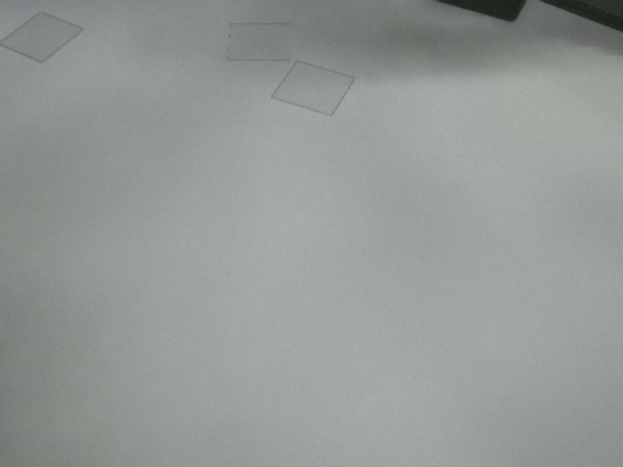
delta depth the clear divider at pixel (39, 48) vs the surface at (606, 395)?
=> about 7.1 inches
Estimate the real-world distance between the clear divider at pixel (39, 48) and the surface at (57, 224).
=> about 7.4 inches
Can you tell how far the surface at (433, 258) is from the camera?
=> about 17.7 inches
